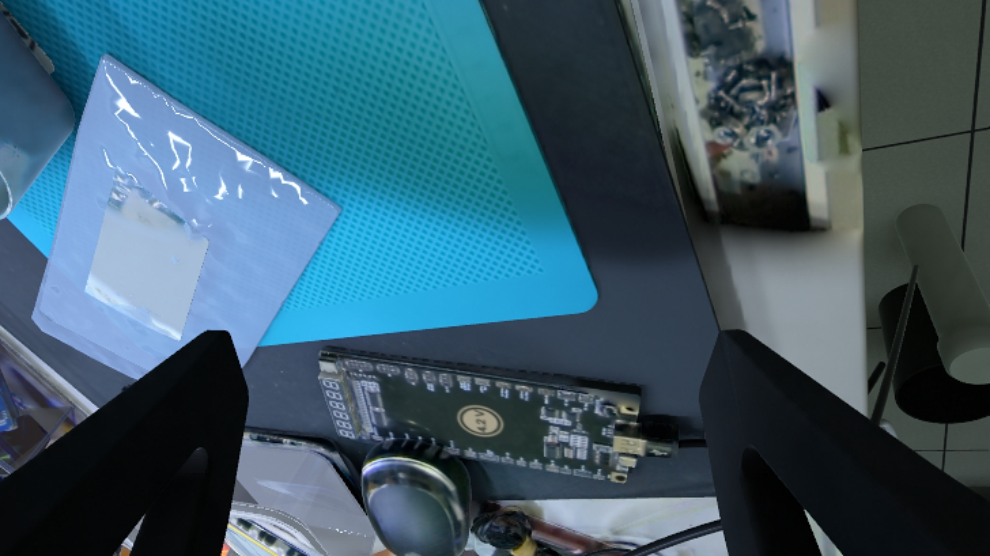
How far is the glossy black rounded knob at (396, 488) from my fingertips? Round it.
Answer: roughly 10 inches
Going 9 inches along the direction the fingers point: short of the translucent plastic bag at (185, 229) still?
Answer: no
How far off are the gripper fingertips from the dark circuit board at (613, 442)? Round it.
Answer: roughly 8 inches
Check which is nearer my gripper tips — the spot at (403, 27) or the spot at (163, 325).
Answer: the spot at (403, 27)
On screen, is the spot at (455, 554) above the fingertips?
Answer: no
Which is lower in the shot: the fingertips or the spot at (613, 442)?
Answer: the spot at (613, 442)
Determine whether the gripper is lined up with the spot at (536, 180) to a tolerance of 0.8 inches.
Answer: no
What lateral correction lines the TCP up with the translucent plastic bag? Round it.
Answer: 4 inches to the left
